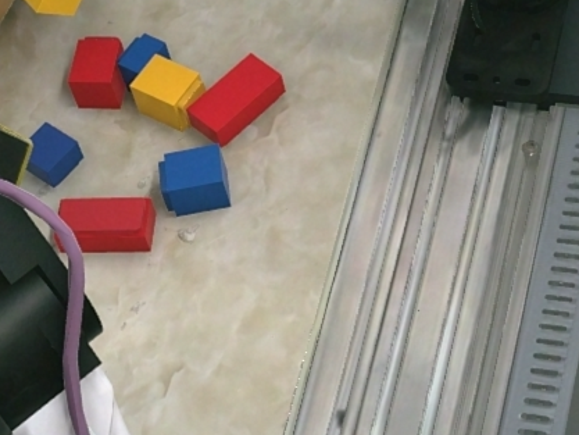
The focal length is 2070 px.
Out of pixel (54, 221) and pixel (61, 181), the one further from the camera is pixel (61, 181).
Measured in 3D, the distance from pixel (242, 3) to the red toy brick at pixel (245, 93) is 0.11 metres.
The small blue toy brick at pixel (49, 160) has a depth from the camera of 1.43 metres.
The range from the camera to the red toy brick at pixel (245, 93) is 1.43 metres.
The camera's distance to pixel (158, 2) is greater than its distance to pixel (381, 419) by 0.21 metres.
